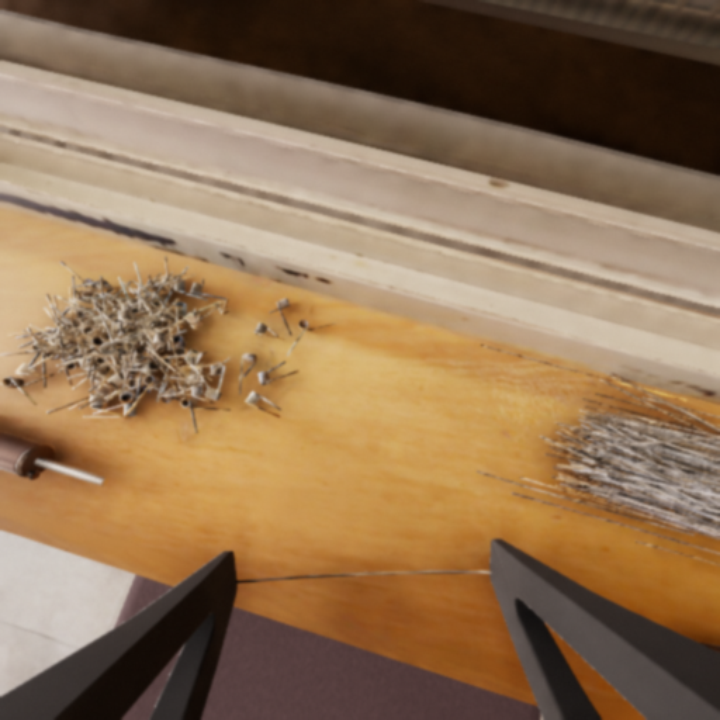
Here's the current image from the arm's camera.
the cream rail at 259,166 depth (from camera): 105 mm
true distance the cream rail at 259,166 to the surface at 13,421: 136 mm
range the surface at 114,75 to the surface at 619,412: 229 mm
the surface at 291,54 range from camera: 166 mm
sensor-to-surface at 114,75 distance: 112 mm
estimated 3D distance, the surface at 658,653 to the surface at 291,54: 258 mm
